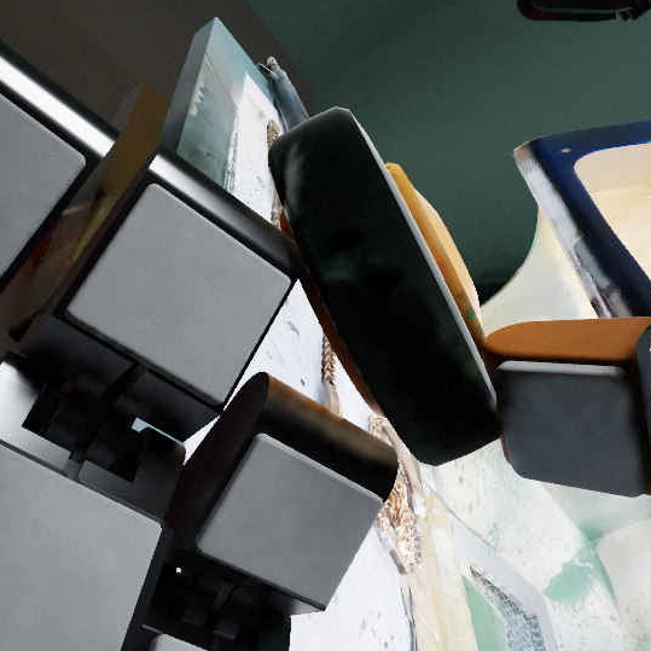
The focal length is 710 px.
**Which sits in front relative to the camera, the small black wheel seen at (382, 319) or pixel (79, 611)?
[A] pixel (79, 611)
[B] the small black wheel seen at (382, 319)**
A

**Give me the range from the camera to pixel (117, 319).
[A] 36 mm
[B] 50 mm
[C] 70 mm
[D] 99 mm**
D

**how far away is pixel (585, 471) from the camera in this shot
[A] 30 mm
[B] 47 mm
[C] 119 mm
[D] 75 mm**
C

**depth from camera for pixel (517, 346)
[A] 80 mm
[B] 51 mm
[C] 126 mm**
C

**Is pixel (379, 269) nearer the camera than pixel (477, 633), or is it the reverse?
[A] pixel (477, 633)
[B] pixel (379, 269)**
B

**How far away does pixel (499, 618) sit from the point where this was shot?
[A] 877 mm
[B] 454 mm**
B

